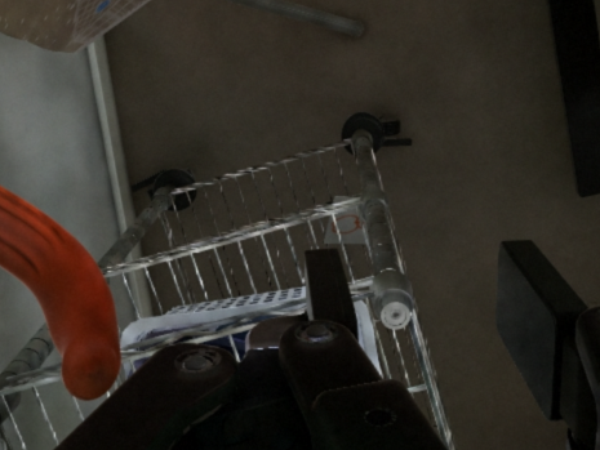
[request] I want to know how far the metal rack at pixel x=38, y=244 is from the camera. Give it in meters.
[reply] around 0.20 metres
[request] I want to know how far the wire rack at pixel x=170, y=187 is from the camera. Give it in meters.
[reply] around 1.49 metres
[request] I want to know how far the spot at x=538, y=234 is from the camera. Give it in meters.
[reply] around 1.68 metres
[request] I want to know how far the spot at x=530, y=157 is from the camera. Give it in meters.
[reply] around 1.63 metres
